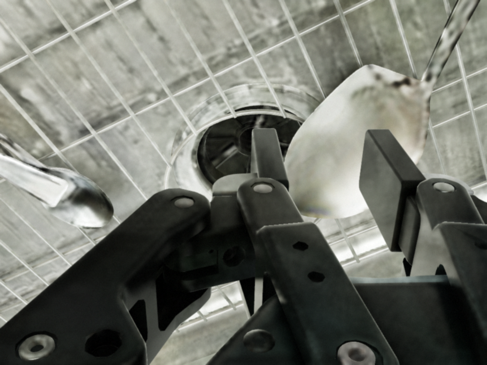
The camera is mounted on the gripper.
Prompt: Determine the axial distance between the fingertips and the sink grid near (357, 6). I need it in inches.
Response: approximately 5.9 inches

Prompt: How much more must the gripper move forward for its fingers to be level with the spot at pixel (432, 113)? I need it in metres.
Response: approximately 0.193 metres

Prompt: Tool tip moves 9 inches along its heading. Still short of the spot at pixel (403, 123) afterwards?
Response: no

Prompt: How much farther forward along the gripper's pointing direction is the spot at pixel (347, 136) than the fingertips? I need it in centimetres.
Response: approximately 16.0 centimetres

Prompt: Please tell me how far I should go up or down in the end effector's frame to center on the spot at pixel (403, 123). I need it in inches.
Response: down by 2.1 inches

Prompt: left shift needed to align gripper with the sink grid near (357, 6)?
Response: no

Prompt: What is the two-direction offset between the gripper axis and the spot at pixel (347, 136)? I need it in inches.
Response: right by 1.9 inches and down by 2.5 inches

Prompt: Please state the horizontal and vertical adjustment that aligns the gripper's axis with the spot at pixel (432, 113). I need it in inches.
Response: right by 4.5 inches and down by 2.4 inches

